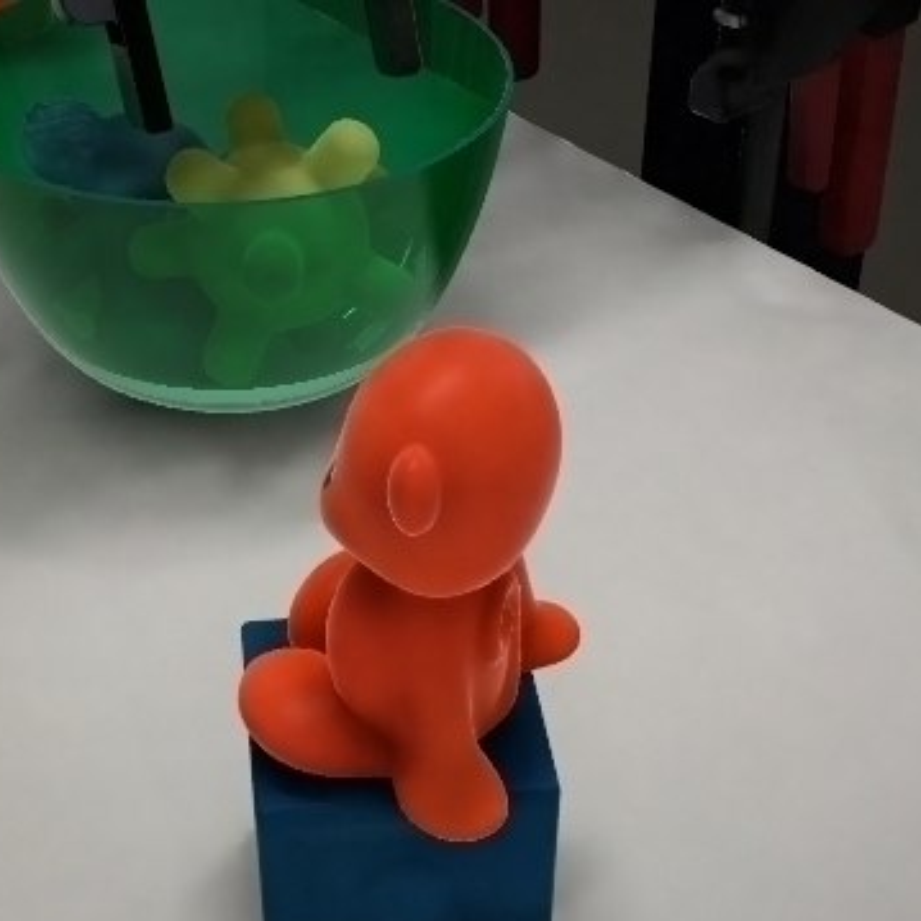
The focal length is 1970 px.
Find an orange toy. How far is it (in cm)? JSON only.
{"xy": [473, 460], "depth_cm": 30.8}
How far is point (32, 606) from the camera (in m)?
0.47
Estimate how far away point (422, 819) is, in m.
0.34
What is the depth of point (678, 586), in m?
0.48
